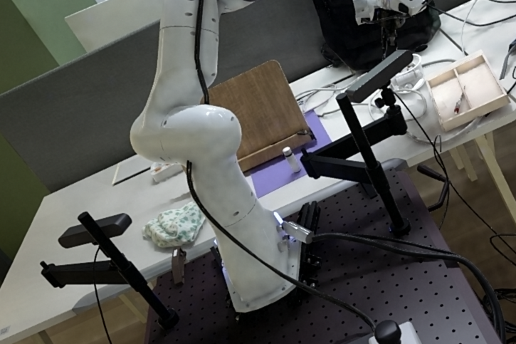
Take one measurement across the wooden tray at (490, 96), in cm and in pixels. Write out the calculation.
True size: about 17.8 cm
Edge pixels: (433, 104), (495, 75)
Apparent size = sqrt((495 - 433)^2 + (104 - 75)^2) = 68 px
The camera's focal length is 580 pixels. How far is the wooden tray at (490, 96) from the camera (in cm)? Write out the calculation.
Distance = focal length * true size / apparent size = 580 * 17.8 / 68 = 151.8 cm
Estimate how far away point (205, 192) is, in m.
1.107
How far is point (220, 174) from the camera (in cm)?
108.5
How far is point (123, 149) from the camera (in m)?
2.210
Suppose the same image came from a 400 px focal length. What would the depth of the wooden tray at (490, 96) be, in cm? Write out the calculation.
Distance = focal length * true size / apparent size = 400 * 17.8 / 68 = 104.7 cm
